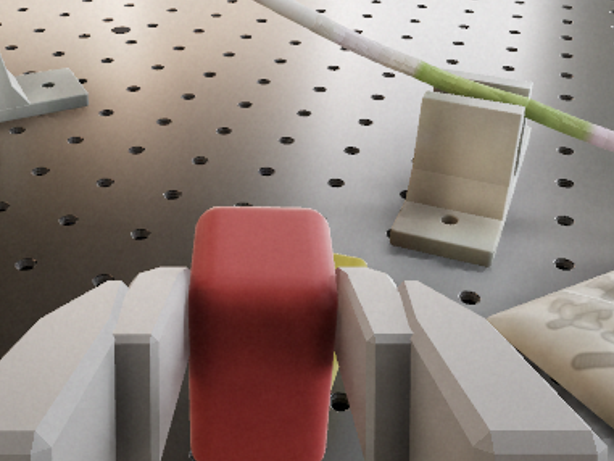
The spot at x=593, y=42 is less than 7 inches from camera, true? Write 1 for yes and 0 for no. 0
Which sits in front relative to the camera, the spot at x=397, y=142 or the red box near x=236, y=321? The red box near x=236, y=321 is nearer the lens.
What's the 3D distance the spot at x=287, y=165 to the red box near x=236, y=321? I'd say 6.6 inches.
So how far away from us is the spot at x=334, y=120 in this picture? About 13.4 inches.
I'd like to know the distance between the bracket fixture near x=485, y=158 and the spot at x=24, y=419. Straight line: 8.3 inches.
The spot at x=593, y=42 from the spot at x=569, y=456, distance? My estimate is 15.0 inches.
distance the spot at x=200, y=340 and the spot at x=397, y=142 It comes to 7.6 inches.
What's the camera's distance to the bracket fixture near x=485, y=158? Estimated at 10.7 inches.
